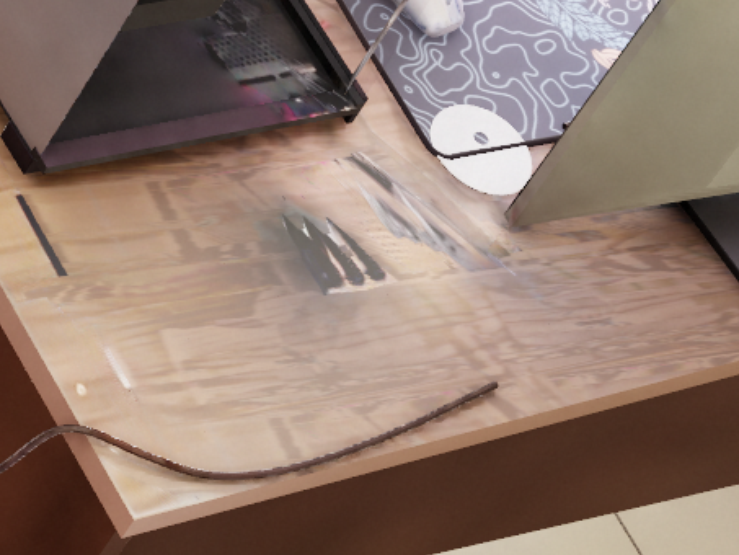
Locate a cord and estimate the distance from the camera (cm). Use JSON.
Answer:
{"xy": [263, 474], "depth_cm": 439.7}

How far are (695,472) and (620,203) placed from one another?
49.9 centimetres

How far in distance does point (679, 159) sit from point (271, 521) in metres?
0.473

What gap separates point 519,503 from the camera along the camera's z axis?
4.983 m

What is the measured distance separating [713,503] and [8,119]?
1.511 m

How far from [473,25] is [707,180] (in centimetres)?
28.7

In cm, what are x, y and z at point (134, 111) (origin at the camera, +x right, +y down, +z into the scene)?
(-19.6, -13.8, 457.2)

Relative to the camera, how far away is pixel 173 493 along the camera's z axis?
4349mm

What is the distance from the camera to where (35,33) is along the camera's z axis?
4.459 m

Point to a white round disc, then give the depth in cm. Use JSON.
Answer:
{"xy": [477, 173], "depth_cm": 474.2}

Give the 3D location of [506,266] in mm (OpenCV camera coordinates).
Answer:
(118, -9, 4688)

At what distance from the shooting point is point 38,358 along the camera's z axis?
4.382 meters

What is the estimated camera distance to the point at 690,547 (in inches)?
227.52

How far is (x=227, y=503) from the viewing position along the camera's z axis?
14.394ft

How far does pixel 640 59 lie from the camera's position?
4.559 meters

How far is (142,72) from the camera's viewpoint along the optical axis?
15.112 ft
